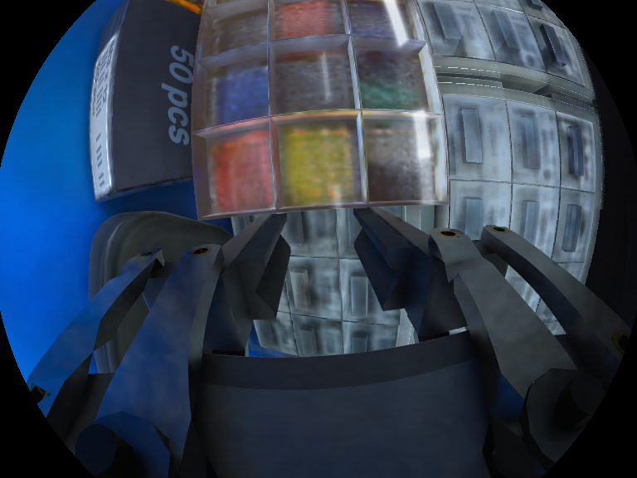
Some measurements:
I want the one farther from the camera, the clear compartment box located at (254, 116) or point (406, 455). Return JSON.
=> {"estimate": "clear compartment box located at (254, 116)"}
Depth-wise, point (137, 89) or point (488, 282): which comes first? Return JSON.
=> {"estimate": "point (488, 282)"}
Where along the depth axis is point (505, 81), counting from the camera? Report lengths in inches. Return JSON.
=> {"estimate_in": 4.1}
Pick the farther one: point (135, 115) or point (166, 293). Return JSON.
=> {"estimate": "point (135, 115)"}
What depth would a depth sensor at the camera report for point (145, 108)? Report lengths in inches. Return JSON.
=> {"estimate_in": 3.4}
